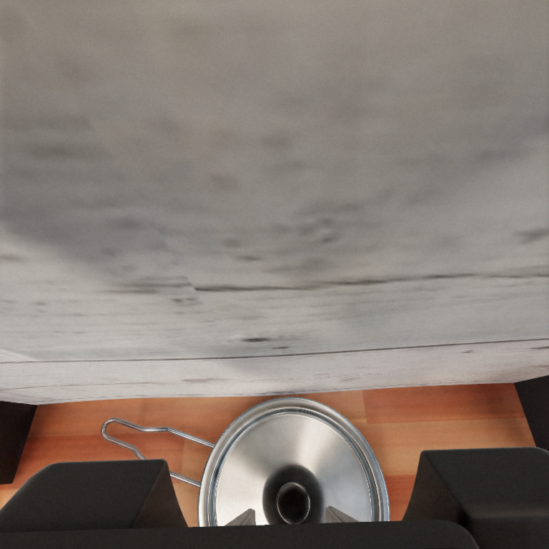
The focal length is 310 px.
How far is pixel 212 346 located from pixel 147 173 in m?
0.066

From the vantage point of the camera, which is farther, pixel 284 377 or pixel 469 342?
pixel 284 377

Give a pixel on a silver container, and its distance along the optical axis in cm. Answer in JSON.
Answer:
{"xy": [124, 444], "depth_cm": 17.4}

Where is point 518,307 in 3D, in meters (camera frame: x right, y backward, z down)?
(0.056, -0.072, 0.008)

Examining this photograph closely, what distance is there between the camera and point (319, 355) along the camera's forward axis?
10.5 centimetres

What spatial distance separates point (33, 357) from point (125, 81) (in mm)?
108

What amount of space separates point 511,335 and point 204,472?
0.155 m

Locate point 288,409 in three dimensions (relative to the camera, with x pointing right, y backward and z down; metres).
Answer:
(0.008, -0.178, 0.077)

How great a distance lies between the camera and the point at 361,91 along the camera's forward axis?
0.023 m

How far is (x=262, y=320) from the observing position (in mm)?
69

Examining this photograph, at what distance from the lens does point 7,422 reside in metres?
0.188

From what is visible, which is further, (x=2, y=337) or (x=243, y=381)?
(x=243, y=381)

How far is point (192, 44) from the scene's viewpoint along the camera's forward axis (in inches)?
0.79

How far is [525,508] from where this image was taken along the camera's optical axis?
0.123 ft

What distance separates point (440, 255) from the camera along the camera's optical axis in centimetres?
4.7

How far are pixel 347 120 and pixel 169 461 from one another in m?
0.223

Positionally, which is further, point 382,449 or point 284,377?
point 382,449

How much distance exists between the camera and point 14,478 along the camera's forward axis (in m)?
0.192
